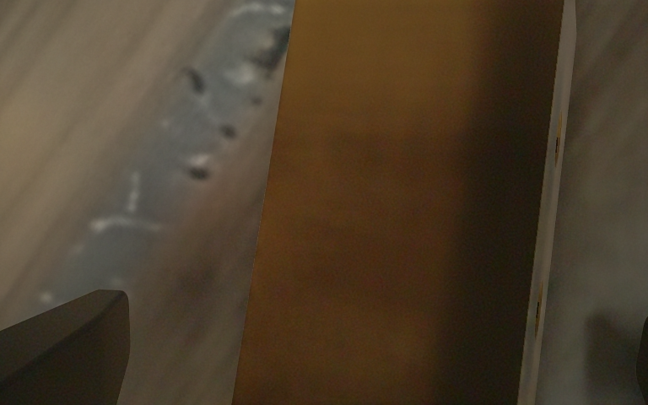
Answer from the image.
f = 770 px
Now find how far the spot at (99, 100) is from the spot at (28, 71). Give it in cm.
About 2 cm.
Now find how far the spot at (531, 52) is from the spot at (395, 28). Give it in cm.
About 2 cm.
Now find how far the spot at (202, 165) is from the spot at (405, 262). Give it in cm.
About 7 cm.
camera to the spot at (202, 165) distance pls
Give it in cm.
I'd say 17 cm.
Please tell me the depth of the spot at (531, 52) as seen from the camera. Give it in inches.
About 4 in from the camera.
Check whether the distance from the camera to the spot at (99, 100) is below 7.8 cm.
no
